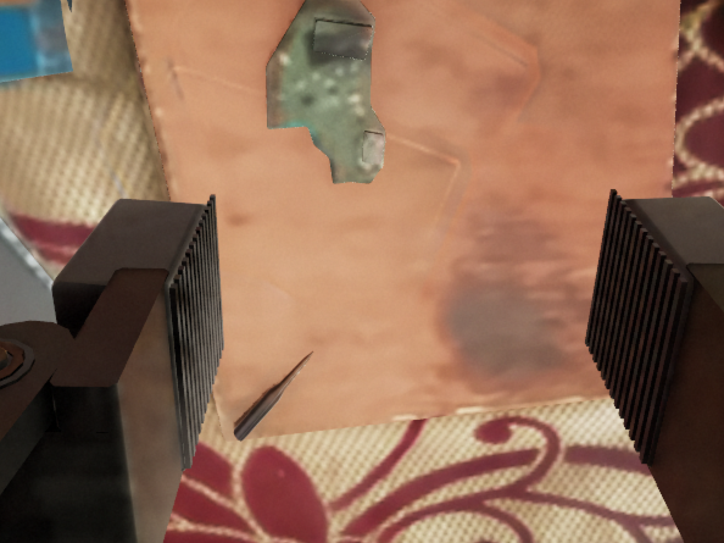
[request] Along the approach vector, what's the offset from the TCP to the small dark pointed rod located at 246,428 in mm?
[reply] approx. 86 mm
[request] What planar nudge makes the fingers point straight at the small dark pointed rod located at 246,428 in mm?
[reply] 32 mm left, then 91 mm down
[request] I need to center on the small green circuit board located at 307,89. Shift left or right?
[reply] left
